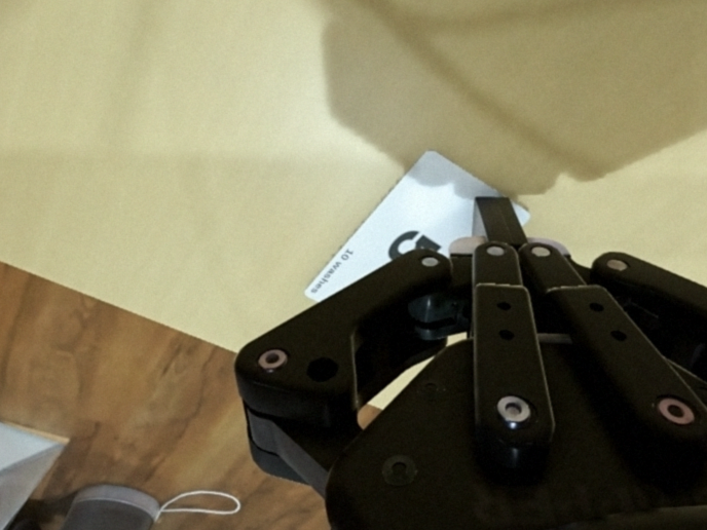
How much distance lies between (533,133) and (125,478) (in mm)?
1483

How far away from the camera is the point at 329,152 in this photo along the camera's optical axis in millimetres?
158

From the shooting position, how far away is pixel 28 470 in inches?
47.09

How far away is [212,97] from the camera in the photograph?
0.489 ft

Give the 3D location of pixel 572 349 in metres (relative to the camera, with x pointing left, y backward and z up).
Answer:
(-0.046, -0.092, -0.017)

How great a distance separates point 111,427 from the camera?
1190 mm

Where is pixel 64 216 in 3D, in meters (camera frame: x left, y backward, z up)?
(0.104, -0.188, 0.020)

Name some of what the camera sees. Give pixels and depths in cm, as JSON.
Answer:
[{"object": "white paper bag", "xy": [7, 469], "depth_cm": 117.9}]

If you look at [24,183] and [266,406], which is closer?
[266,406]

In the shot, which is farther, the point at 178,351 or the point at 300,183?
the point at 178,351

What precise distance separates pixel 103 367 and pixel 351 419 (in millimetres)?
1073

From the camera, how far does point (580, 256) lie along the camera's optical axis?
0.581 ft

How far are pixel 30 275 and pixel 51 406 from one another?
0.408 metres

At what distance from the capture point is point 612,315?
3.53 inches

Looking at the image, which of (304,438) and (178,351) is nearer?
(304,438)

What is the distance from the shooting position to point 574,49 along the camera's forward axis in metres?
0.126

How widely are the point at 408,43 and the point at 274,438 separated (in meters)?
0.109

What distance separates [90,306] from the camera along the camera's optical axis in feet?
2.994
